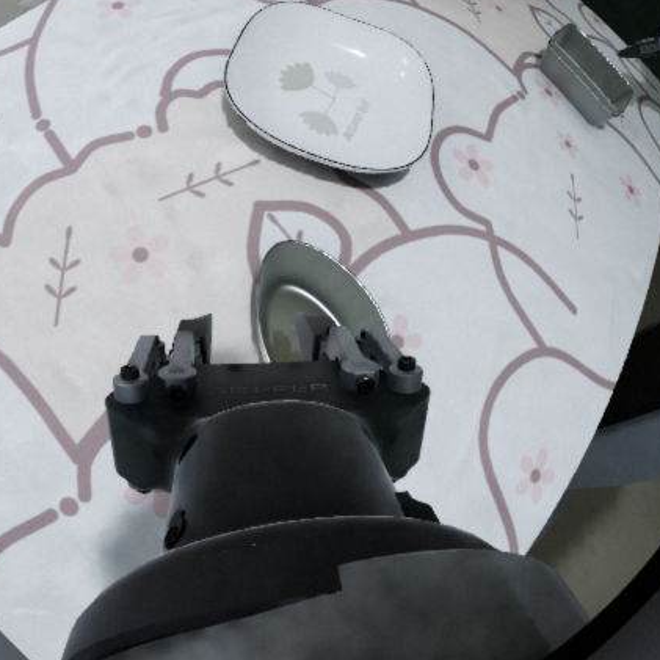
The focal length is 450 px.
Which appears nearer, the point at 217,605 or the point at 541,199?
the point at 217,605

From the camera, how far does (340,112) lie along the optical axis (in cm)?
37.4

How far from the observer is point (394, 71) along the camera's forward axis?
39.1 cm

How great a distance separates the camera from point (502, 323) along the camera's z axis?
381 millimetres

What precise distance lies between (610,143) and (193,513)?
667 mm

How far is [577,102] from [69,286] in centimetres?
61.7

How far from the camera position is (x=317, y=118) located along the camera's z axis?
364mm

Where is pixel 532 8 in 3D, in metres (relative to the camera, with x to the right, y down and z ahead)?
(0.358, -0.482, 0.555)

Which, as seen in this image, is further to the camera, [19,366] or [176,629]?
[19,366]

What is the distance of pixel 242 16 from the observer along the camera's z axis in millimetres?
376

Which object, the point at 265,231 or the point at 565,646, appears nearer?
the point at 565,646

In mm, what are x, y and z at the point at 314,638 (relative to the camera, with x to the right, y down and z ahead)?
(0, 26, 33)

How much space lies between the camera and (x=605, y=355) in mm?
418

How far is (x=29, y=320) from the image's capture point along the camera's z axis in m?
0.264

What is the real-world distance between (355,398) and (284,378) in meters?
0.024

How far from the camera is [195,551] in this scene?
45 millimetres

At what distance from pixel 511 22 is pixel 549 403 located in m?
0.515
